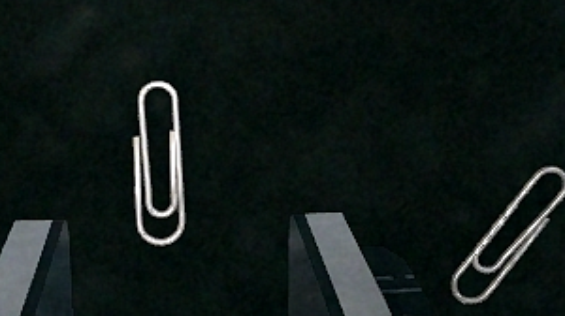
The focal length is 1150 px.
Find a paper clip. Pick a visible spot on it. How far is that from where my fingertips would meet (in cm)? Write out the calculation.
Where the fingertips would meet: at (180, 301), depth ≈ 15.4 cm
Paper clip: at (176, 198), depth ≈ 19.7 cm
Ahead = object depth - fingertip depth = 19.7 - 15.4 = 4.3 cm
Right of the fingertips ≈ -0.2 cm
Down from the fingertips ≈ -1.1 cm
Total distance = √(ahead² + right² + down²) = √(4.3² + (-0.2)² + (-1.1)²) = 4.4 cm
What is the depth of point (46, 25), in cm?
19.1
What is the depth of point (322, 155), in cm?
19.9
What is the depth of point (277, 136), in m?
0.198
